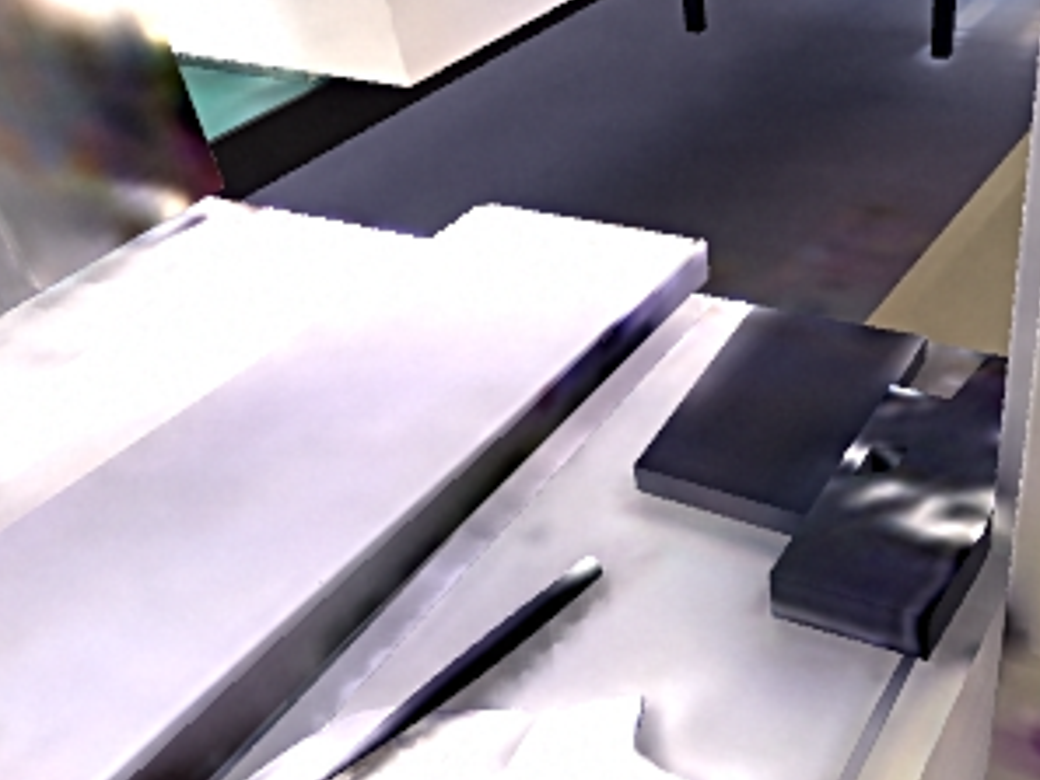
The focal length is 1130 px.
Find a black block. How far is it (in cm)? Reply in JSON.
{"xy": [922, 512], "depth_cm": 31.4}
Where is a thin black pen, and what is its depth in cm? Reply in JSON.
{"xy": [488, 655], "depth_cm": 30.1}
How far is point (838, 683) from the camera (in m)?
0.294
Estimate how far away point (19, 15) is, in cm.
46.3
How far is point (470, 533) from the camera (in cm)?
35.3
